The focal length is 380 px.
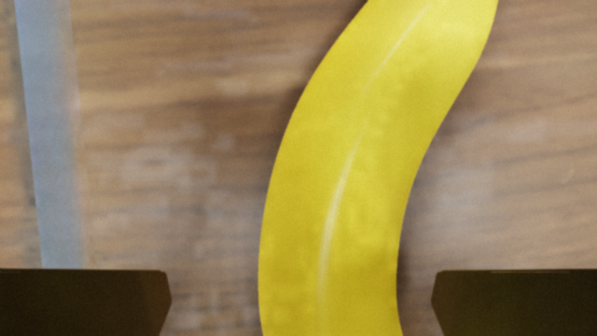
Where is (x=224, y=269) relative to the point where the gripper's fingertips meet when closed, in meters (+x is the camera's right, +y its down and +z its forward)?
(-0.025, 0.000, 0.019)

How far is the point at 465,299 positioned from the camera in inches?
3.38

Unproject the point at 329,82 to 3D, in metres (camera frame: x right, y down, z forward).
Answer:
(0.008, -0.022, 0.096)

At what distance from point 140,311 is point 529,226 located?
119 mm

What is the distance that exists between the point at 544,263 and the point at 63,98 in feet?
0.548

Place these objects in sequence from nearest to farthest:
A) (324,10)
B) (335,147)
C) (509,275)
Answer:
(509,275), (335,147), (324,10)

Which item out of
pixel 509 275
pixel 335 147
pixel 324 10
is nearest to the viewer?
pixel 509 275

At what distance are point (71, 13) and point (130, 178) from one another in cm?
5.8

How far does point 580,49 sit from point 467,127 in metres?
0.045

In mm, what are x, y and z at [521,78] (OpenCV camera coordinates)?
(73, -29, 123)

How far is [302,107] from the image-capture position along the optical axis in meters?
0.100

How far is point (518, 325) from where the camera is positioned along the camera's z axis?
67mm

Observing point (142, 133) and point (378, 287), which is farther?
point (142, 133)

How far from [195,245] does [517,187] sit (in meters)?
0.107

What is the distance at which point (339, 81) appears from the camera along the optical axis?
0.310 feet

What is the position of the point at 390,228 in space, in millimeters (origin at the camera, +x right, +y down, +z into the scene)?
(23, 15, 94)

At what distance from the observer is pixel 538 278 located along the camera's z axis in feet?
0.200

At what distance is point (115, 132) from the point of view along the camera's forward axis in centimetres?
12.4

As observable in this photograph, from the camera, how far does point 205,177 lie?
124 millimetres

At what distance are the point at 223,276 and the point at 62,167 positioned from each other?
2.52 inches

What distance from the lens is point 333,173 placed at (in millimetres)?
89

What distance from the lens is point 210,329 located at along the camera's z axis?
12.4 centimetres

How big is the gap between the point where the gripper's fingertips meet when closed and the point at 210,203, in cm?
4.1

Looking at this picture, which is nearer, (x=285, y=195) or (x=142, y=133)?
(x=285, y=195)

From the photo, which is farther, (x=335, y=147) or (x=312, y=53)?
(x=312, y=53)

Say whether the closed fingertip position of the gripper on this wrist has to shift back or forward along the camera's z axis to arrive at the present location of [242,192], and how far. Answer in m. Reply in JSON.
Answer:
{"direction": "forward", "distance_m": 0.018}

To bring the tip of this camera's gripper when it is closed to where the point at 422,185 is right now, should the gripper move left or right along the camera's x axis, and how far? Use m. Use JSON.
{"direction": "right", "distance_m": 0.040}
